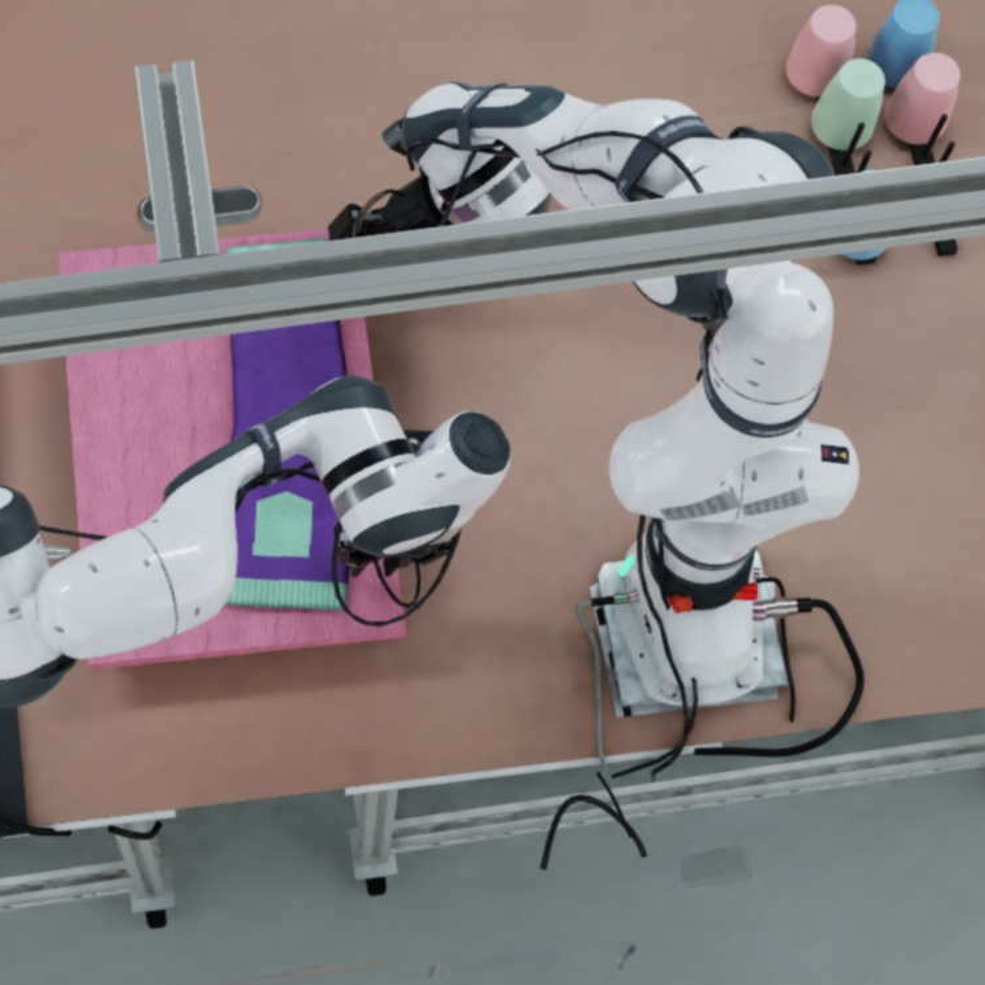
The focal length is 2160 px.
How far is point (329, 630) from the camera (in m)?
2.447
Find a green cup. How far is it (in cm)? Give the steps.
Location: (844, 99)
Opposite edges: (830, 147), (872, 62)
Size in pixels = √((872 - 830)² + (147 - 62)²) = 95 px
Physical size ≈ 12.4 cm
Distance from the camera = focal length · physical size / size in pixels = 2160 · 12.4 / 95 = 281.9 cm
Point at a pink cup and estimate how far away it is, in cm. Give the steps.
Location: (836, 42)
Opposite edges: (797, 89), (848, 10)
Size in pixels = √((848 - 797)² + (89 - 10)²) = 94 px
Physical size ≈ 12.4 cm
Distance from the camera = focal length · physical size / size in pixels = 2160 · 12.4 / 94 = 284.9 cm
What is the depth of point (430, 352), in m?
2.666
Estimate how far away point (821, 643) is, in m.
2.541
